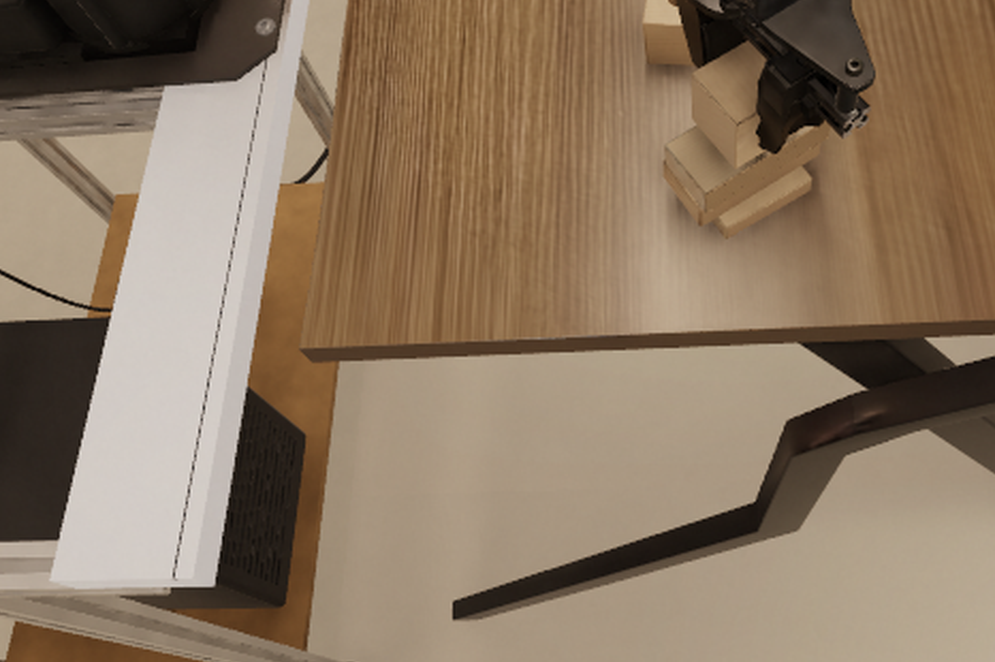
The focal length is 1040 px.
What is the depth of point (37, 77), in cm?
53.1
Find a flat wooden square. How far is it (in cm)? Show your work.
Location: (731, 221)
Edge pixels: (718, 230), (810, 175)
Size in the image = sqrt((810 - 718)^2 + (230 - 175)^2) = 107 px
Physical size: about 4.5 cm
Depth = focal length * physical size / size in the image = 1040 * 4.5 / 107 = 43.7 cm
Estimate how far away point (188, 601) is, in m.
0.883
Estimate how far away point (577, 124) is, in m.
0.470
